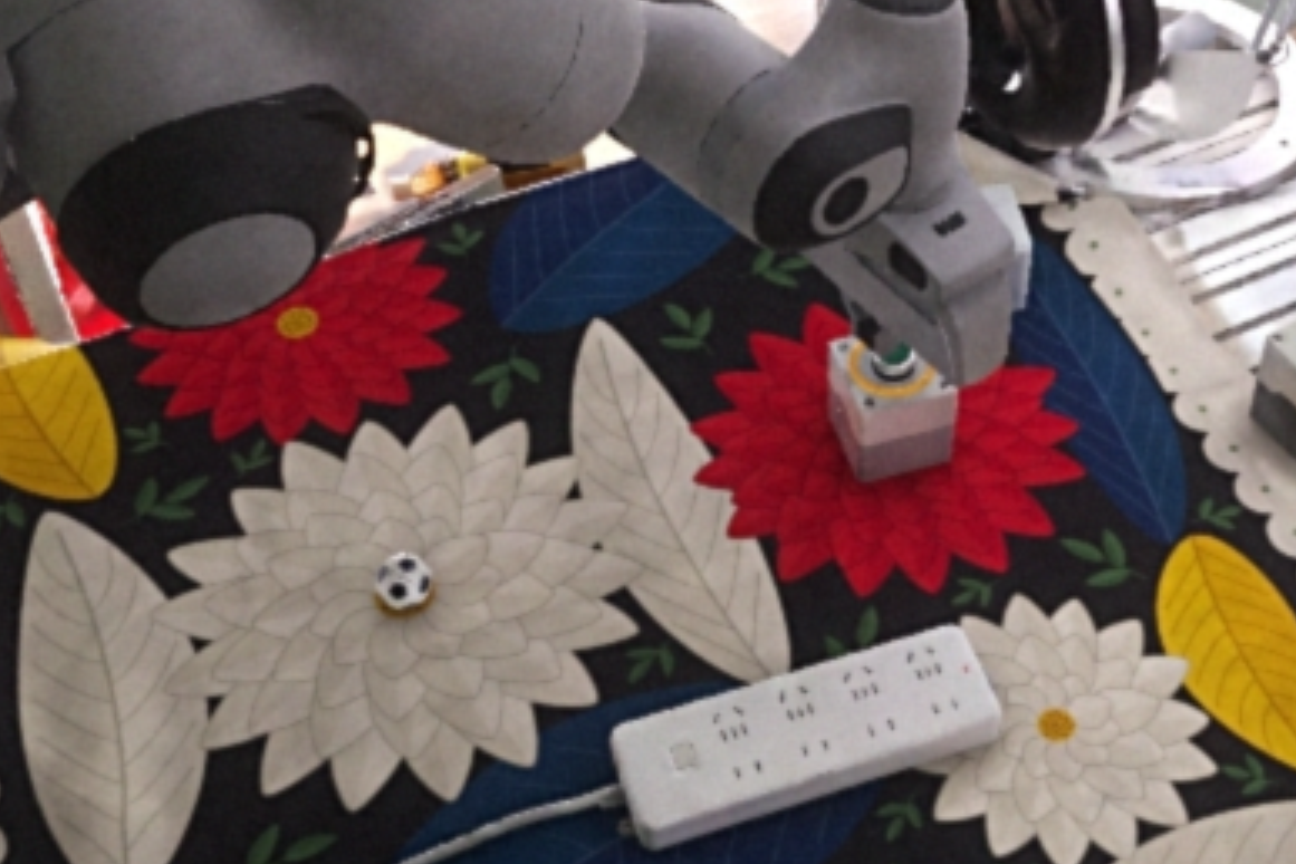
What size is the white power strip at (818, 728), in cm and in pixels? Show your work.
Actual span ≈ 24.6 cm
Edge pixels: (598, 800), (991, 673)
Span in pixels = √((991 - 598)² + (800 - 673)²) = 413 px
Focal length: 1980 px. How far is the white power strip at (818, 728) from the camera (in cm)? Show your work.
Distance = focal length × actual span / span in pixels = 1980 × 24.6 / 413 = 117.9 cm
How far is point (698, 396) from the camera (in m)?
1.407
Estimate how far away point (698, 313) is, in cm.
146.7
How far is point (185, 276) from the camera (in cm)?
72.7
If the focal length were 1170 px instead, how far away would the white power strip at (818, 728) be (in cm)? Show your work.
Distance = focal length × actual span / span in pixels = 1170 × 24.6 / 413 = 69.7 cm
